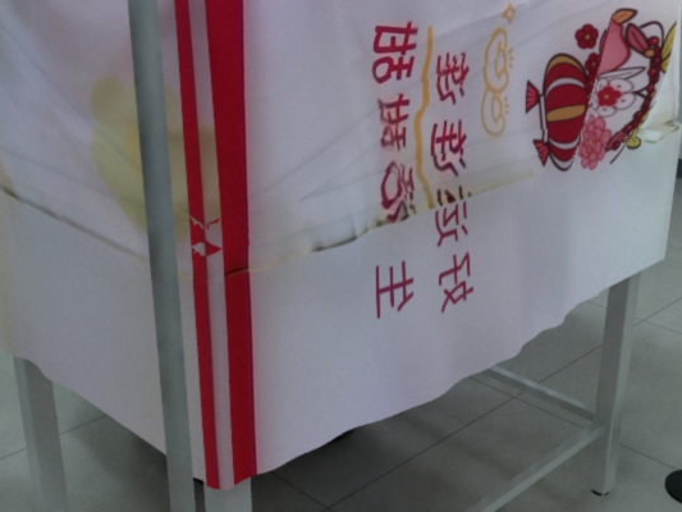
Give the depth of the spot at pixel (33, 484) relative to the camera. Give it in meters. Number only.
1.48

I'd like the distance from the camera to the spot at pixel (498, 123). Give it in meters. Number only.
1.19

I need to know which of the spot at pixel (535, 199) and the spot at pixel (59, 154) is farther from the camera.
spot at pixel (535, 199)

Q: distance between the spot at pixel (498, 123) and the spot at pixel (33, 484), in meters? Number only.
0.93

